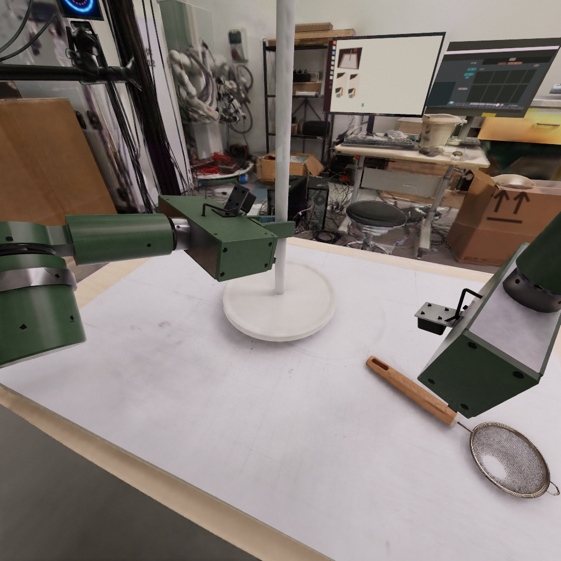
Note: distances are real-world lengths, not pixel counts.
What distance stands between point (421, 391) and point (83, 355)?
0.502m

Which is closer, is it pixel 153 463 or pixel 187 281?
pixel 153 463

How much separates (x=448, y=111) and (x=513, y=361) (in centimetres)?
193.6

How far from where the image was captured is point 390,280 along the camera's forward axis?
20.99 inches

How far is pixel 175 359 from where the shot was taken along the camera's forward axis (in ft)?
1.266

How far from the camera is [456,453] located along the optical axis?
28.7 centimetres

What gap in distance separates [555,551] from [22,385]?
64.1cm

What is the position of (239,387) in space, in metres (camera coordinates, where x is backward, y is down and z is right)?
(-0.351, 0.151, -0.058)

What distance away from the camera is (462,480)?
26.8 centimetres

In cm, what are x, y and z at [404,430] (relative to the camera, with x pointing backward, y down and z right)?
(-30.6, 18.5, 15.3)

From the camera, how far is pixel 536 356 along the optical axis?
150 millimetres

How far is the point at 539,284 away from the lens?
0.163 metres

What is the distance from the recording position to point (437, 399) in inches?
12.47

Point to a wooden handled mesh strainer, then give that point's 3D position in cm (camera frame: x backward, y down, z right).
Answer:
(444, 410), at (-30.6, 16.0, 20.2)

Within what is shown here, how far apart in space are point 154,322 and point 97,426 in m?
0.170

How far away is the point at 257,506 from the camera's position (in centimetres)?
25.3

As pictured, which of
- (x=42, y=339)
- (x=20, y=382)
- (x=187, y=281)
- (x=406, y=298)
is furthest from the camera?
(x=187, y=281)

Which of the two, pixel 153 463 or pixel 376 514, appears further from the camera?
pixel 153 463
